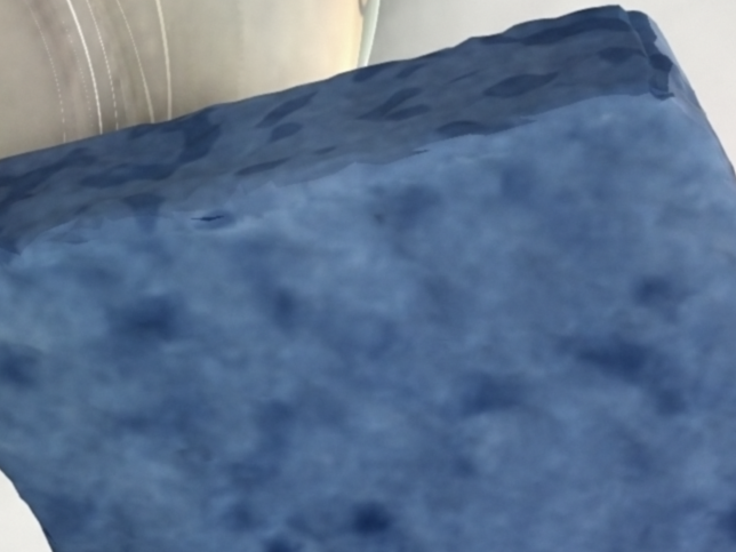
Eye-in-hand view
Depth estimate for the spot at [48, 201], please. Measure in centimeters. Leave out the unit. Answer: 9.6
Camera distance of the blue sponge at [538, 382], in centimeters? Leave out the unit. Answer: 9.8
What is the depth value of the spot at [535, 320], in centimeters? Leave out the unit. Answer: 9.4
I'd like the distance from the camera to the spot at [517, 410]. Measure in centimeters. Leave out the unit. Answer: 10.0
